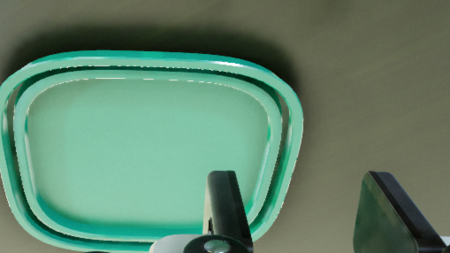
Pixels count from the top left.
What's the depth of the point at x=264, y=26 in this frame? Approx. 0.177 metres
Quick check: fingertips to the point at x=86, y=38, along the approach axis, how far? Approx. 0.031 metres
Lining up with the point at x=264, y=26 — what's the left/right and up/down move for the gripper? Left: 0.005 metres, then up: 0.037 metres
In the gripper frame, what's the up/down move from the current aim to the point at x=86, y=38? Up: 0.034 metres
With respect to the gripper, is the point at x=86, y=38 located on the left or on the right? Left
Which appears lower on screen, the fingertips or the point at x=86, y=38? The fingertips
